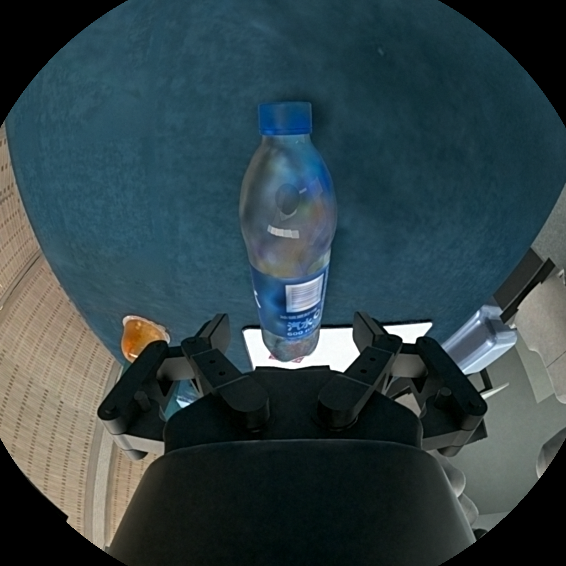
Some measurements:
[request] Vertical misalignment, gripper frame, to the surface at (204, 186): how much and which way?
[reply] 10 centimetres up.
[request] Does the hand's line of travel pass the surface at (289, 328) at a distance of 0.8 centimetres or less?
[reply] No.
[request] How far must the jaws travel forward to reach the level of the surface at (289, 328)?
[reply] About 3 centimetres.
[request] For the surface at (204, 186), what's the left/right correction for the gripper?
[reply] 7 centimetres to the left.
[request] Is the surface at (426, 254) leftwards compared to the claw?
[reply] No.
